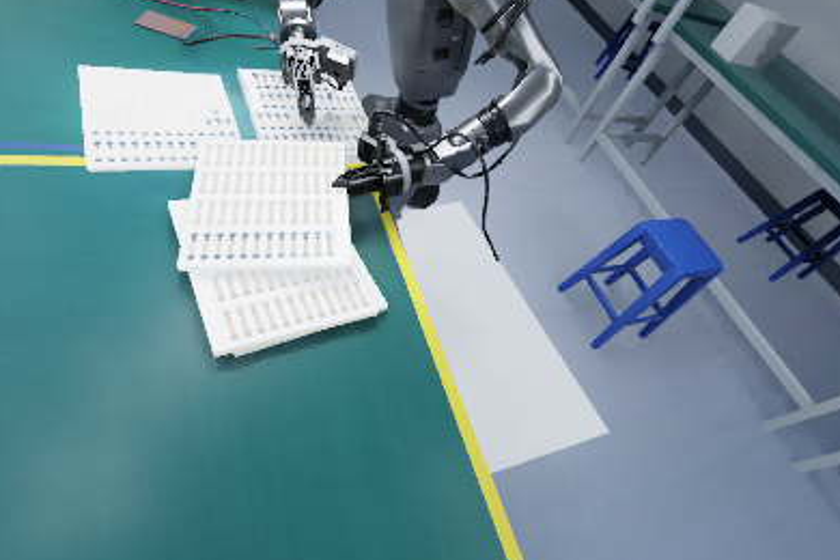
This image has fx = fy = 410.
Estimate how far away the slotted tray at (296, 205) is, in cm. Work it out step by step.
Physical span: about 20.9 cm
Opposite edges: (190, 205), (346, 205)
Span in the image = 346 - 190 = 156 px
Depth = focal length * physical span / span in the image = 410 * 20.9 / 156 = 54.9 cm
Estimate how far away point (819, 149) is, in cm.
148.8
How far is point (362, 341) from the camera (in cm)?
55.1
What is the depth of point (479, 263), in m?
1.782
